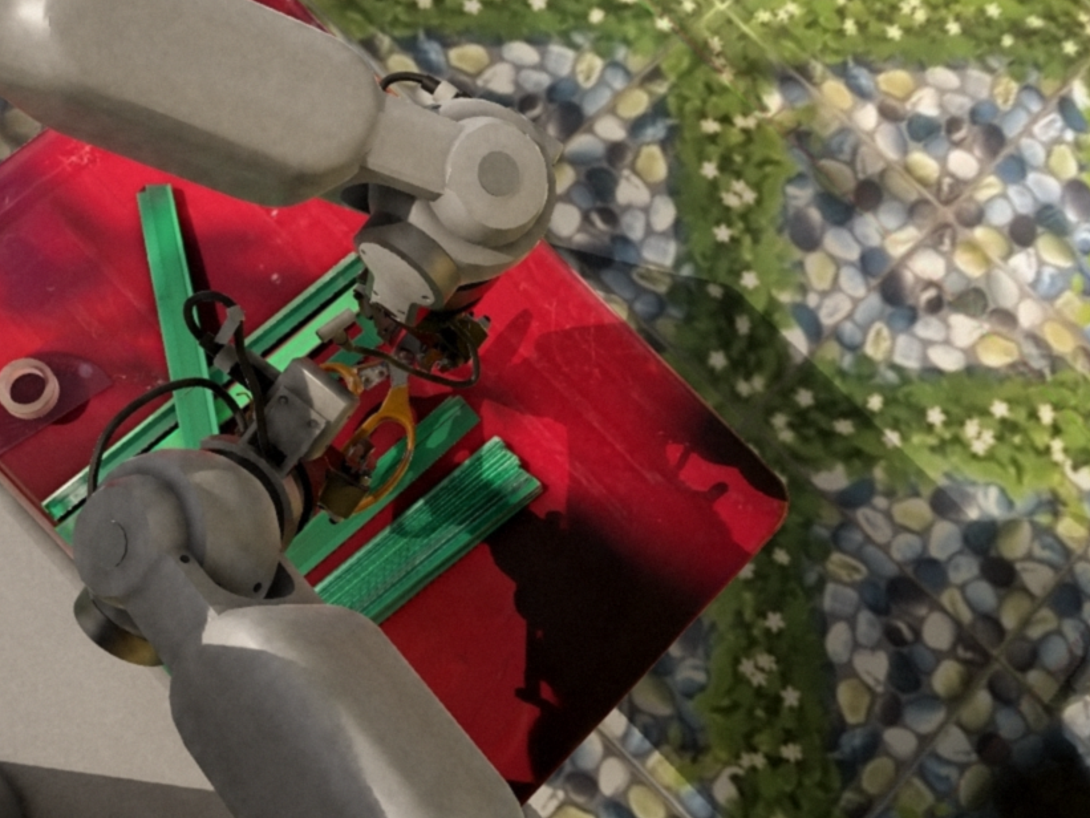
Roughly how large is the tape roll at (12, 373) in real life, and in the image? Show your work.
Actual size ~ 4.4 cm
Edge pixels: (5, 366), (48, 410)
Size in the image = sqrt((48 - 5)**2 + (410 - 366)**2) = 62 px
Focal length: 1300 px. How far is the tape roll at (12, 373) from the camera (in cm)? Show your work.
Depth = focal length * actual size / size in the image = 1300 * 4.4 / 62 = 92.3 cm
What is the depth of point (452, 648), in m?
0.96
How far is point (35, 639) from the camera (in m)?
1.14
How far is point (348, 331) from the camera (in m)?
1.01
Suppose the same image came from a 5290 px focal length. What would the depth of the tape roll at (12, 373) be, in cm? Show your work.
Depth = focal length * actual size / size in the image = 5290 * 4.4 / 62 = 375.4 cm
